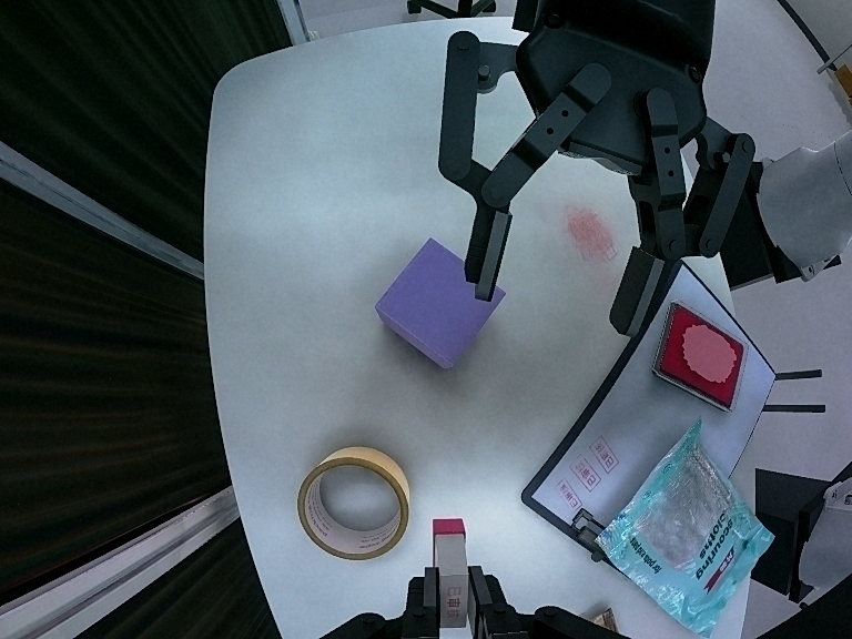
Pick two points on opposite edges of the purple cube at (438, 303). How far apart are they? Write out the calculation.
Actual size ≈ 7.0 cm
Edge pixels: (399, 274), (477, 332)
Apparent size = √((477 − 399)² + (332 − 274)²) = 97 px
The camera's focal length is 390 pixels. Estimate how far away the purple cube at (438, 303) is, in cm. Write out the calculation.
Depth = focal length × actual size / apparent size = 390 × 7.0 / 97 = 28.1 cm
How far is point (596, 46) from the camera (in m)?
0.110
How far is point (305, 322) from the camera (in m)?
0.336
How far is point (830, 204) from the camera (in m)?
0.254
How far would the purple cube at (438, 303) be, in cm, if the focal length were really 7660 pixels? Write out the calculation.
Depth = focal length × actual size / apparent size = 7660 × 7.0 / 97 = 552.8 cm
